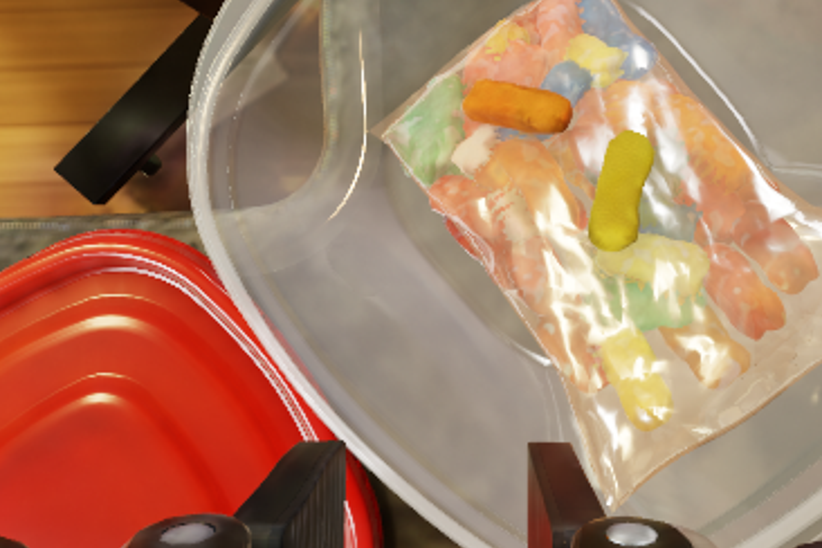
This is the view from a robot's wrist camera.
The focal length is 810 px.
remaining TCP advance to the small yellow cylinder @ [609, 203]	0.07 m
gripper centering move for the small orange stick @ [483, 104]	right by 0.01 m, up by 0.07 m
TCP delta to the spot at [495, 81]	right by 0.01 m, up by 0.08 m, forward by 0.09 m
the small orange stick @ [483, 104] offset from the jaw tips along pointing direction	0.09 m
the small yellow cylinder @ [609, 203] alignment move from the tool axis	right by 0.04 m, up by 0.05 m
